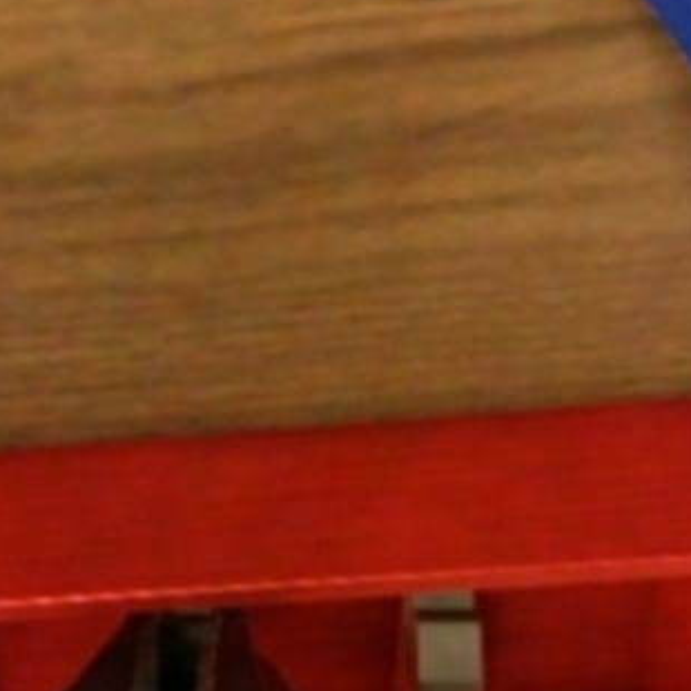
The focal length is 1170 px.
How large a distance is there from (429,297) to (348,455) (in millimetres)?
22

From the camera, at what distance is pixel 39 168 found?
131 millimetres

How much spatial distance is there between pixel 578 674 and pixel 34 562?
0.299ft

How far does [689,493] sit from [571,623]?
0.04m

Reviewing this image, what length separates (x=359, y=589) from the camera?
0.13m

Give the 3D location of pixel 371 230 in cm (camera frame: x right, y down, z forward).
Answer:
(0.3, -1.3, 13.9)

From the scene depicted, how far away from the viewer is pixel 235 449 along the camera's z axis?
0.496 ft

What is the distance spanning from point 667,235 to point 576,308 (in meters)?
0.01

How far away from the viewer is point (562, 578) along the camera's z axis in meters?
0.13

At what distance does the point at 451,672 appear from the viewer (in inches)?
6.10

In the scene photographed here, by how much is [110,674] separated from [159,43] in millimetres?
69

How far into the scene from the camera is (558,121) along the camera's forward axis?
133mm

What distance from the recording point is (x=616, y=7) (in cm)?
12.6

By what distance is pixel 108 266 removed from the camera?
139 mm

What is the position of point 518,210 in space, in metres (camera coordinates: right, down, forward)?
(0.020, -0.015, 0.139)

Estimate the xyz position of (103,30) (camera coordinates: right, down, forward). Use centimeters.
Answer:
(-2.5, -3.2, 12.3)

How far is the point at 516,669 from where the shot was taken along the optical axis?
0.598ft
